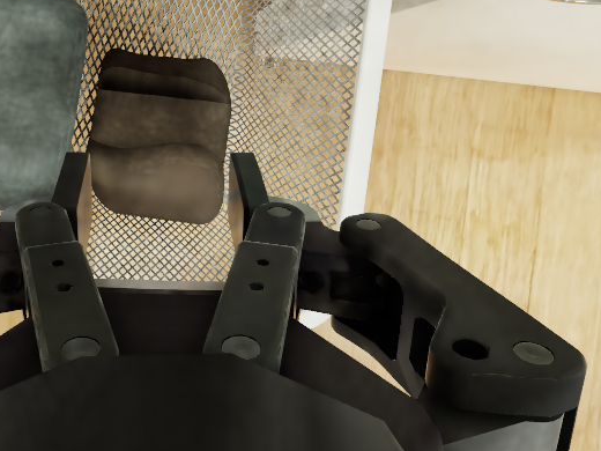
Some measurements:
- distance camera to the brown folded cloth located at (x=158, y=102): 0.452m
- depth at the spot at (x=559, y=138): 1.462m
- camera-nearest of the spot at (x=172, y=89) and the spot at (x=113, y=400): the spot at (x=113, y=400)
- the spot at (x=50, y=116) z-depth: 0.420m
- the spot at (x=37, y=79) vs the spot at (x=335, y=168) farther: the spot at (x=335, y=168)
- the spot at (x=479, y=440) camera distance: 0.131m
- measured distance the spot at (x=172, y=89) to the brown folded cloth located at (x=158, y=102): 0.021m
